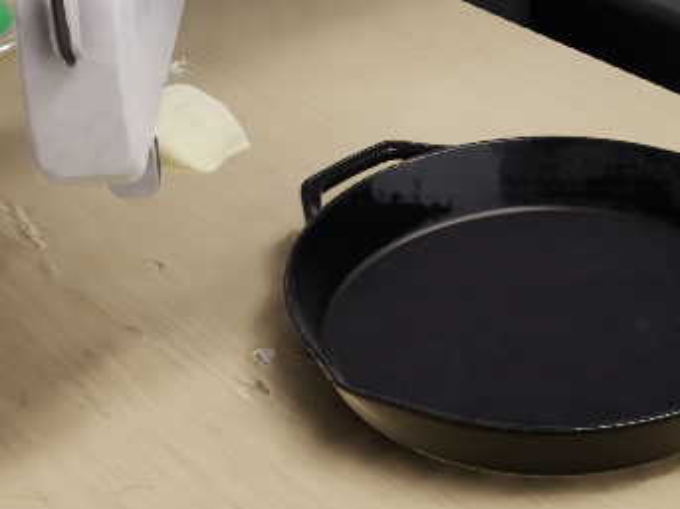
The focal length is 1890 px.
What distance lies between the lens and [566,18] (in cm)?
131.2

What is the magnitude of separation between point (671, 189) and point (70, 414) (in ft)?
0.919

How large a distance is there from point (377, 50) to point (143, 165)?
0.413 meters

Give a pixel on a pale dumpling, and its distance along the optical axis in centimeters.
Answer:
[183,133], 71.5 centimeters

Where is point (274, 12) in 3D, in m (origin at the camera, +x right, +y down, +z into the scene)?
(-0.037, -0.137, 1.065)

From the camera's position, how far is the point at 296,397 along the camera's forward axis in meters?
0.760

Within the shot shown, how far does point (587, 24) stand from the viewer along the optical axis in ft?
4.254

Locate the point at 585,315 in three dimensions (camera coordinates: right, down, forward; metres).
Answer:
(0.102, 0.025, 0.786)

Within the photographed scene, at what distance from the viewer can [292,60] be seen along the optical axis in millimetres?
1013

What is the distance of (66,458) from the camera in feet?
2.418

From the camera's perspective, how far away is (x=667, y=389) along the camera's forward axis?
0.741 metres

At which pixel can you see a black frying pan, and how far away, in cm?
(595, 319), 78.4 cm

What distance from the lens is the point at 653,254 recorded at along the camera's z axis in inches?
32.36

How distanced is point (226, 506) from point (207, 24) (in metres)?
0.416

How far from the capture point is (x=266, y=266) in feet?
2.766
